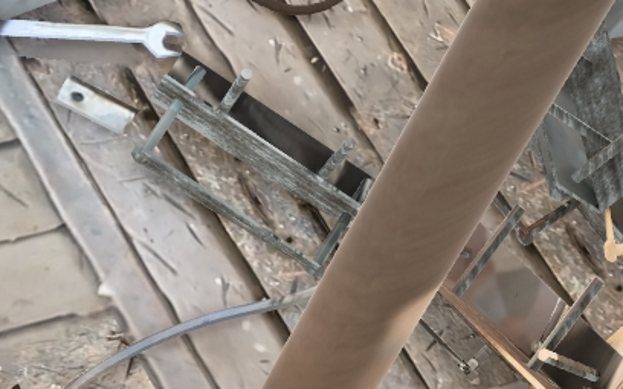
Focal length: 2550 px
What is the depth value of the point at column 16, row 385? ~1.58 m
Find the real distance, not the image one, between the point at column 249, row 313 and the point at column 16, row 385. ~0.18 m
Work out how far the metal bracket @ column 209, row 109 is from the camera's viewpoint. ~1.74 m
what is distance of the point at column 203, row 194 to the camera ~1.73 m
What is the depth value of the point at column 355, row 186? ~1.79 m
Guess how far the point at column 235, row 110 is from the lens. ~1.79 m
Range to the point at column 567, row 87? ~1.85 m
